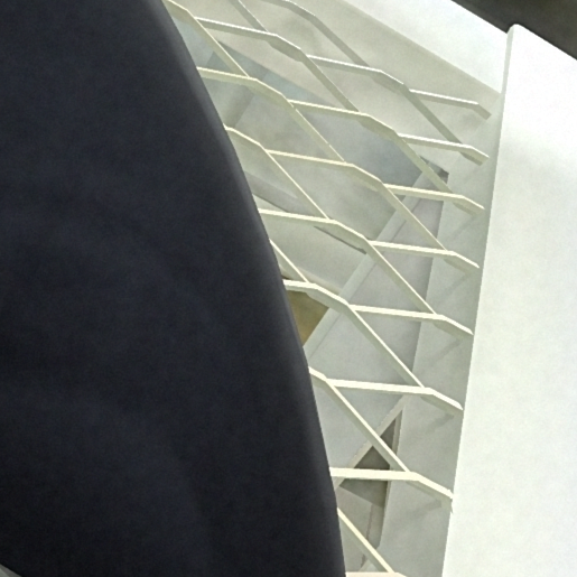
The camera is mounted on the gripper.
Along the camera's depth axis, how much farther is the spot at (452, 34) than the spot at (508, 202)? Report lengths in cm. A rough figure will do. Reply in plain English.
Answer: The spot at (452, 34) is more remote from the camera than the spot at (508, 202) by 6 cm.
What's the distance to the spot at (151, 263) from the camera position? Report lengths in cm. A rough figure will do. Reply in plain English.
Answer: From the viewpoint of this photo, the spot at (151, 263) is 7 cm away.
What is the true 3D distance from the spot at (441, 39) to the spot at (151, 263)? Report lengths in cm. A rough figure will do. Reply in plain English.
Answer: The distance of the spot at (441, 39) from the spot at (151, 263) is about 31 cm.
